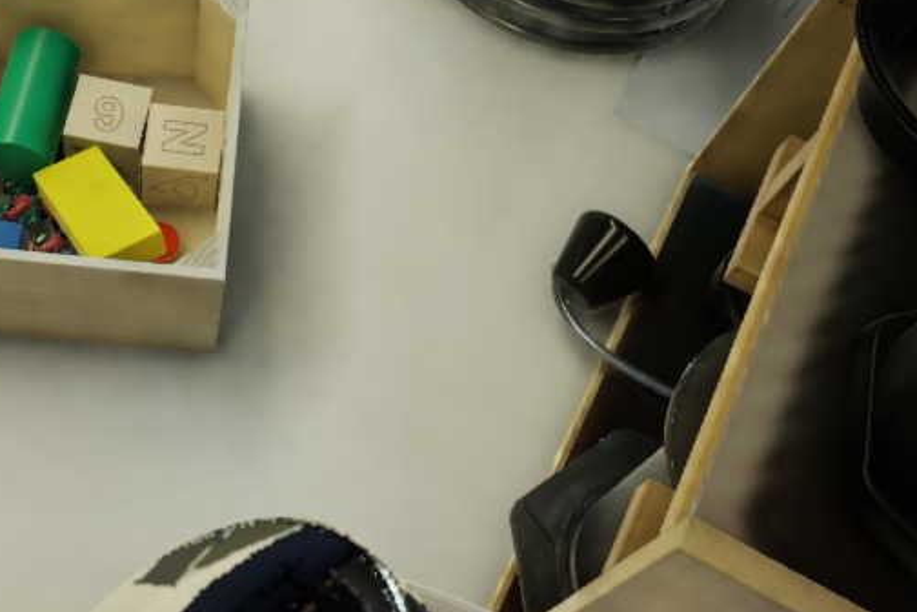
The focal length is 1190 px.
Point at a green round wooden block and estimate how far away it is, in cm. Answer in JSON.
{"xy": [30, 141], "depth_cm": 44.9}
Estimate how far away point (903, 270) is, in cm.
28.2
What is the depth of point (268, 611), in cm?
25.6
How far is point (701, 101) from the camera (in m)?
0.543
